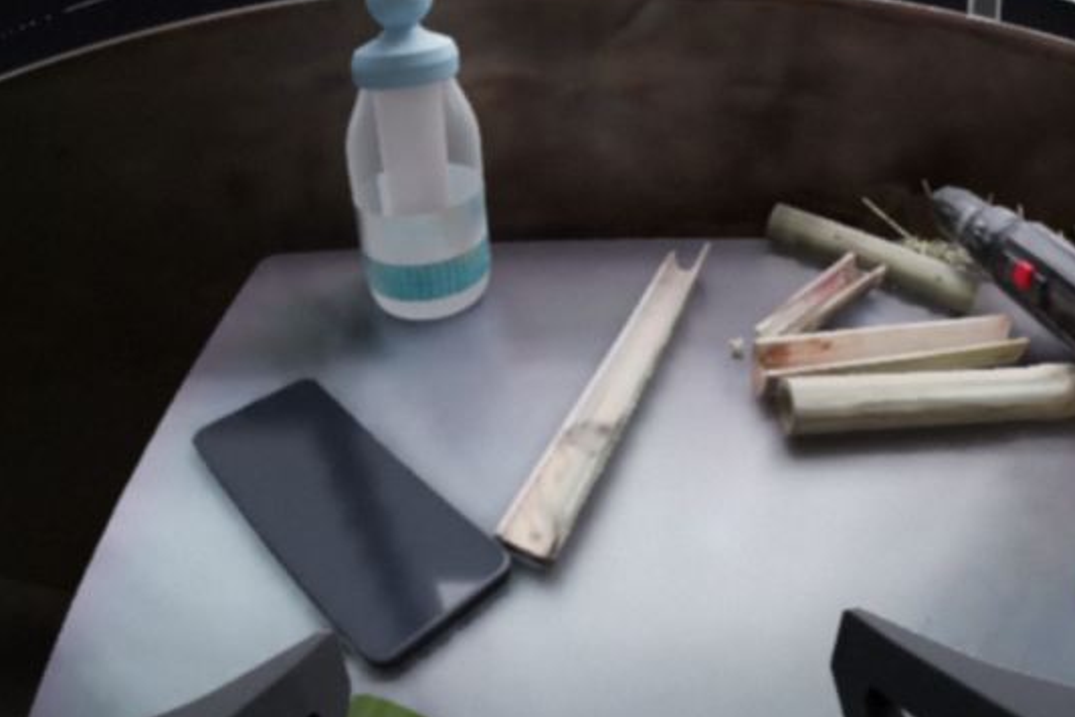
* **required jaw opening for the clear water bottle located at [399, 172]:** 3.2 inches.
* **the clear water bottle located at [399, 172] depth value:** 13.6 inches.
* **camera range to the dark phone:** 10.3 inches.
